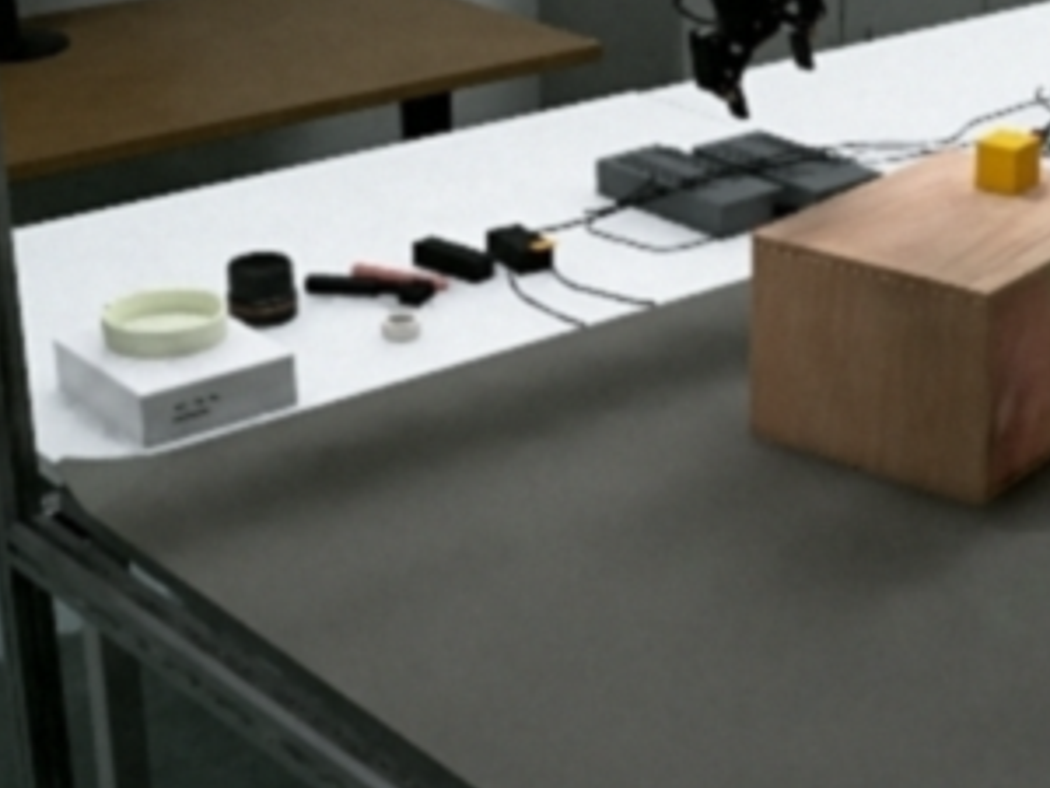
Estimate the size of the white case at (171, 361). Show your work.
Actual size ≈ 20.6 cm
Edges: (63, 392), (261, 336)
Size in pixels = √((261 − 63)² + (392 − 336)²) = 206 px
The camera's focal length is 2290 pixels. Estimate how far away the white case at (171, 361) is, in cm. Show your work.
Depth = focal length × actual size ÷ size in pixels = 2290 × 20.6 ÷ 206 = 229.0 cm
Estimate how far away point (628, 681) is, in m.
1.781
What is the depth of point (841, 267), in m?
2.091
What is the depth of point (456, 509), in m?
2.061
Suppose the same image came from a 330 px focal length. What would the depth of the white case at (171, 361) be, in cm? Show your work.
Depth = focal length × actual size ÷ size in pixels = 330 × 20.6 ÷ 206 = 33.0 cm
